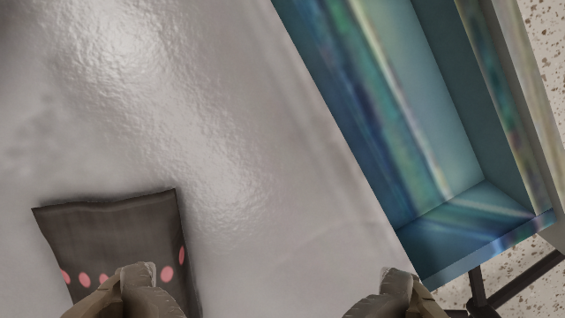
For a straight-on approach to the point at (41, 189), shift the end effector 107 mm to the left and 36 mm up.
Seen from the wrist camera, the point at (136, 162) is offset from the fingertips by 63 mm to the left.
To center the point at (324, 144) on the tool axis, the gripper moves 26 mm to the right and 56 mm up.
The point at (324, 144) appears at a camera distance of 241 mm.
